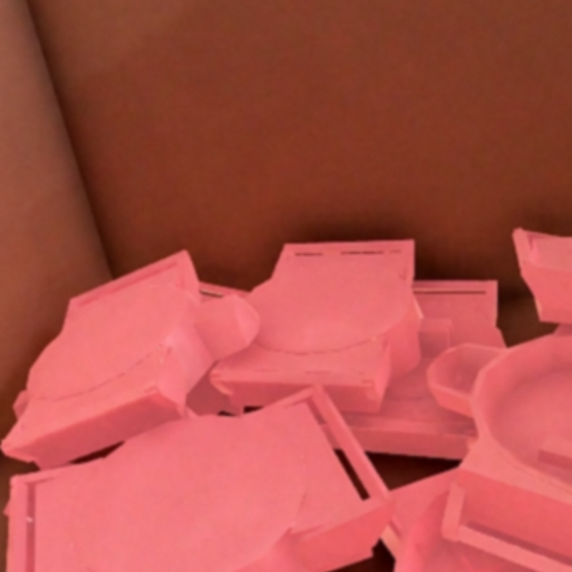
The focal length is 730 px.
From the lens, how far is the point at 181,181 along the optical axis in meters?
0.205

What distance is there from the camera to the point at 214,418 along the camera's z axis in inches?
5.22

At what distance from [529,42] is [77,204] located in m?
0.126

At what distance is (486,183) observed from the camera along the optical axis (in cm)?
18.5

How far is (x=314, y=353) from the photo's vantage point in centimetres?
14.9

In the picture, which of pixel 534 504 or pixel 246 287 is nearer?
pixel 534 504

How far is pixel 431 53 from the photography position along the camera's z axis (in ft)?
0.570

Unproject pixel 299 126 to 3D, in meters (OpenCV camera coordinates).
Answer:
(0.003, -0.041, 0.190)

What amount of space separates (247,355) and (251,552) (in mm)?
55

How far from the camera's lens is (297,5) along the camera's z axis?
0.575 feet

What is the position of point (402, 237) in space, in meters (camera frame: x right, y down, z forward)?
(0.031, -0.013, 0.198)

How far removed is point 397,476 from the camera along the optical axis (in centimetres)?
14.7

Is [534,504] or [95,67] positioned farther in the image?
[95,67]

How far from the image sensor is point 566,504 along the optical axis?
0.103 m

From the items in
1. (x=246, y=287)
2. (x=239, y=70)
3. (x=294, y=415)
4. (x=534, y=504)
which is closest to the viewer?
(x=534, y=504)

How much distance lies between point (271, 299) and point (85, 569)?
0.079 metres

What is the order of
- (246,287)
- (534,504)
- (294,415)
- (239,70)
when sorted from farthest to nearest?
(246,287)
(239,70)
(294,415)
(534,504)

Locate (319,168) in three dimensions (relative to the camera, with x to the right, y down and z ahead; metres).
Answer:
(0.009, -0.031, 0.194)

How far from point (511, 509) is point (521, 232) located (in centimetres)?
7.2

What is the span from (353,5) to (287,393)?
3.57 inches

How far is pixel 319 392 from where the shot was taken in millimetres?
135

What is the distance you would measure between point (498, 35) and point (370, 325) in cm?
7.2

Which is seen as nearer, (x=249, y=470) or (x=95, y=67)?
(x=249, y=470)
